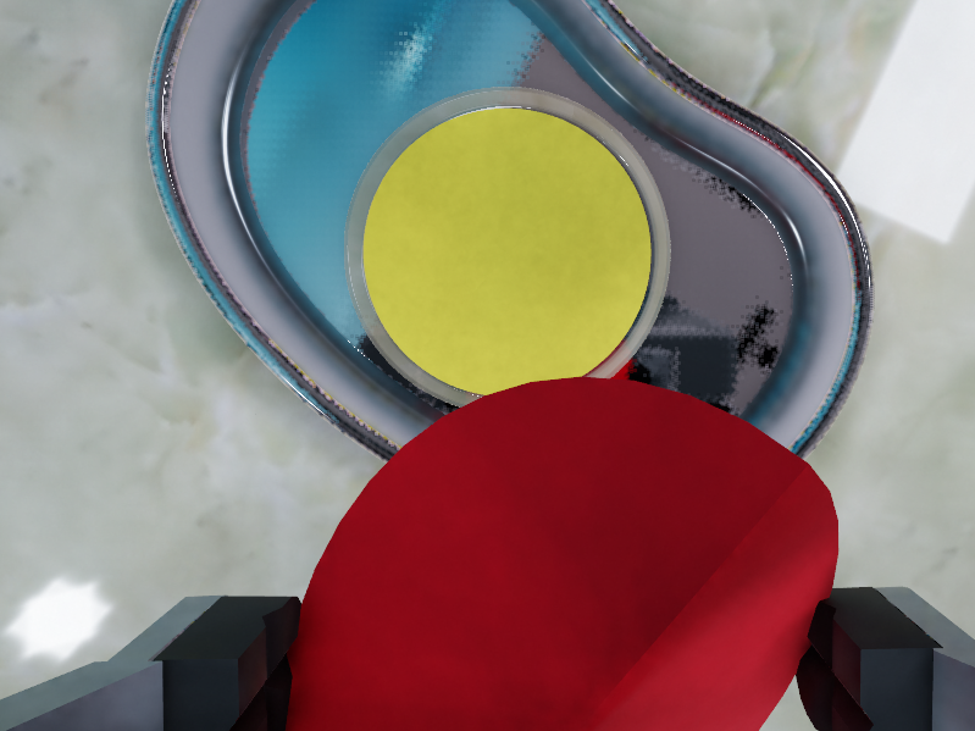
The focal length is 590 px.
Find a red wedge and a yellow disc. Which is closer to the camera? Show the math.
Red wedge: at (636, 615), depth ≈ 6.4 cm
Yellow disc: at (481, 266), depth ≈ 16.1 cm
Compare the depths: 6.4 < 16.1
Closer to the camera: red wedge
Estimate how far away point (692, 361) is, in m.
0.168
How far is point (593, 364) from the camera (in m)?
0.164
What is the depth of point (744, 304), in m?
0.168
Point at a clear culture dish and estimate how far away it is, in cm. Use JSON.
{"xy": [397, 147], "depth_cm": 15.3}
